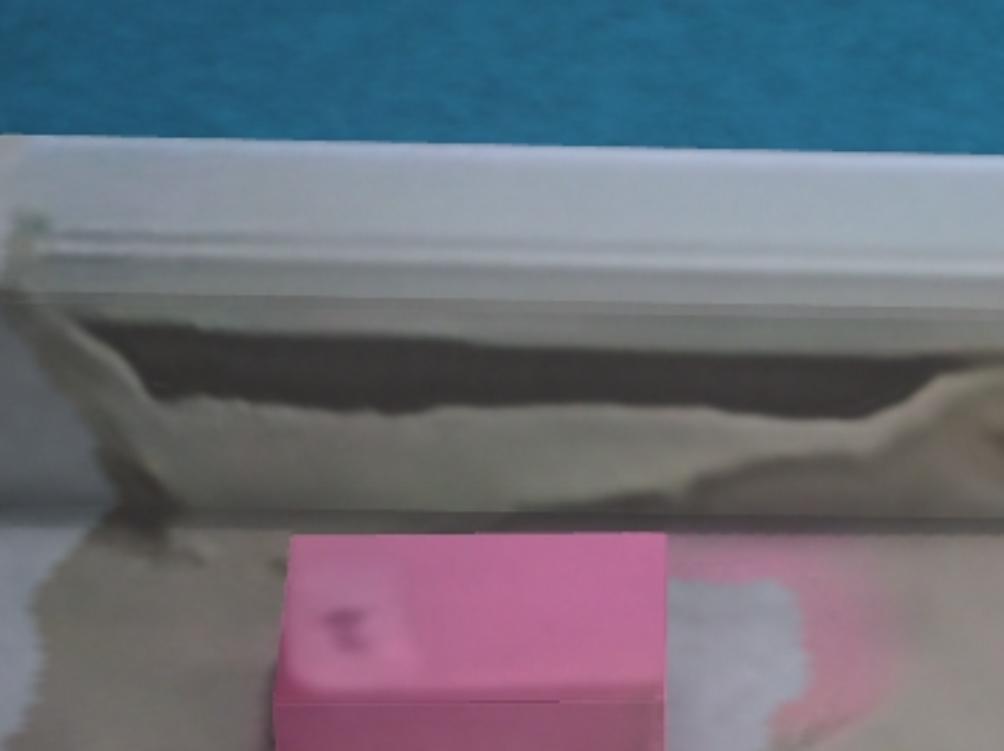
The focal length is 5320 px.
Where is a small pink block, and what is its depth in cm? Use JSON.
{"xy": [406, 693], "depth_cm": 83.7}
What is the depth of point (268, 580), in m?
0.901
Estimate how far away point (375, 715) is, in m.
0.836
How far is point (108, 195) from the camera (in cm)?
91.7
